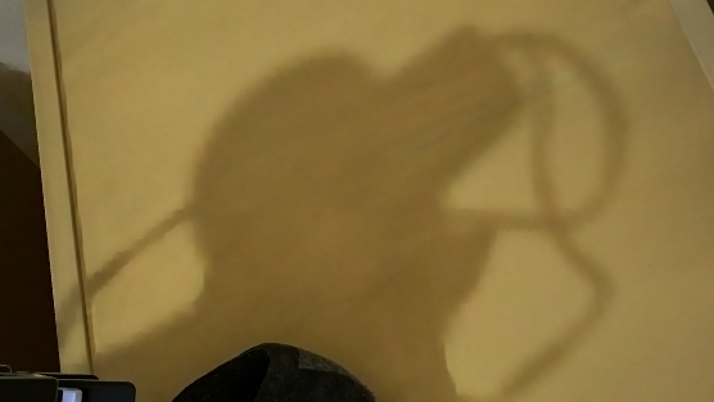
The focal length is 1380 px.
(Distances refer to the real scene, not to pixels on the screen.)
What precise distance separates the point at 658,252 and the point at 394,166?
155 millimetres

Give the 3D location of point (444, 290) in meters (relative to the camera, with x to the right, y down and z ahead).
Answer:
(0.045, 0.046, 0.700)

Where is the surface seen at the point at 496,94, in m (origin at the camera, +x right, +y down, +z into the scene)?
(0.076, -0.058, 0.752)

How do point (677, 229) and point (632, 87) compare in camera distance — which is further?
point (632, 87)

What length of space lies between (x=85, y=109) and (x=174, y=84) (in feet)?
0.199

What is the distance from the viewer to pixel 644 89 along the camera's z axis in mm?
721

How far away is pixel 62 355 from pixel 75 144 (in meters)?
0.147

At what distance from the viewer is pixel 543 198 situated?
708mm

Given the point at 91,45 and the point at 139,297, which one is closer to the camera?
the point at 139,297

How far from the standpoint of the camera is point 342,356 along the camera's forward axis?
70.0 cm

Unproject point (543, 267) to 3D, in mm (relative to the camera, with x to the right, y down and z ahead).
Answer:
(93, 33, 687)

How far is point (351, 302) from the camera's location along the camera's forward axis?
2.346 feet

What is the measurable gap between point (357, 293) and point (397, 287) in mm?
22

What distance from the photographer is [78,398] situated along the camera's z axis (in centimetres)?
54.9

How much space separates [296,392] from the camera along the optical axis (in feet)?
2.032

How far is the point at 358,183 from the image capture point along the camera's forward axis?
0.752 m

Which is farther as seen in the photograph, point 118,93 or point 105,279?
point 118,93

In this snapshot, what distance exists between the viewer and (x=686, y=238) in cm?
66.9

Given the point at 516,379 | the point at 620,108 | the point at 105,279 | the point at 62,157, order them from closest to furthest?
the point at 516,379
the point at 620,108
the point at 105,279
the point at 62,157

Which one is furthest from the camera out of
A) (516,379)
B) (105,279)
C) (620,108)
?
(105,279)

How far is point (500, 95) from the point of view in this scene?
75.0 centimetres

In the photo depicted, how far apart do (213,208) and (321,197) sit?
0.215ft

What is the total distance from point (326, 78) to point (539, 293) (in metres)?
0.197
